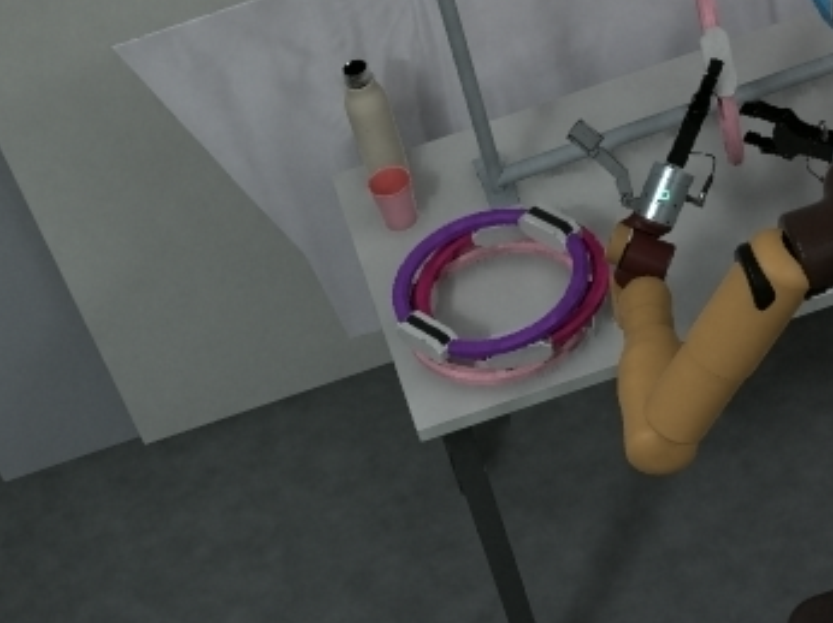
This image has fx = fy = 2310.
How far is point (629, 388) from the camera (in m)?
2.881
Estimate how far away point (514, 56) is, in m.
3.582
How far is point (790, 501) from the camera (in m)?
3.873
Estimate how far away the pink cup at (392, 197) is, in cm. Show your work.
Real span ≈ 9.5 cm
Edges: (386, 168), (399, 230)
Apparent span = √((399 - 386)² + (230 - 168)²) = 63 px
Distance from the camera = focal length × real span / apparent span = 2310 × 9.5 / 63 = 348.3 cm
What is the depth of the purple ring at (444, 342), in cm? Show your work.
Real span ≈ 27.9 cm
Edges: (392, 299), (589, 266)
Apparent span = √((589 - 392)² + (299 - 266)²) = 200 px
Distance from the camera = focal length × real span / apparent span = 2310 × 27.9 / 200 = 322.2 cm
